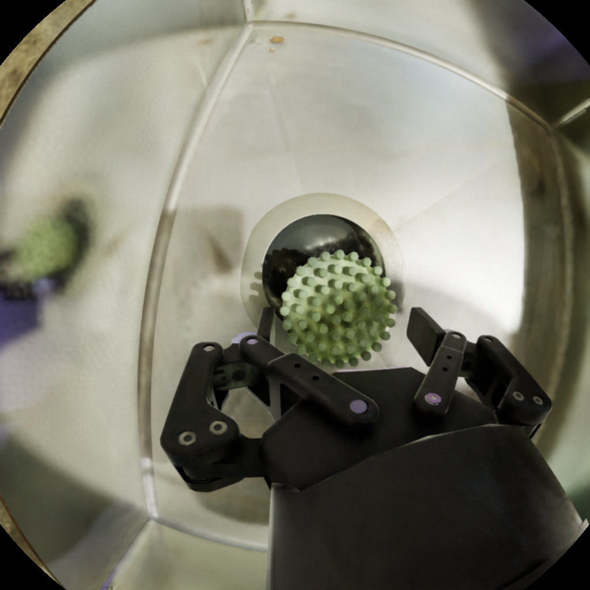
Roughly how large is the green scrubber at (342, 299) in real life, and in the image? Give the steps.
Real size ≈ 6.0 cm
Endpoints: (318, 360), (358, 259)
Size in pixels = √((358 − 318)² + (360 − 259)²) = 109 px
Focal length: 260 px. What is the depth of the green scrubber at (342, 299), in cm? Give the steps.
Distance = focal length × real size / size in pixels = 260 × 6.0 / 109 = 14.3 cm
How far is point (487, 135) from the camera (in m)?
0.167
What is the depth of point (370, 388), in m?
0.084
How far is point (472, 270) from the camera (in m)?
0.169
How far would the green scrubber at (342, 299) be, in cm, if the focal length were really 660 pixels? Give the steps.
Distance = focal length × real size / size in pixels = 660 × 6.0 / 109 = 36.3 cm
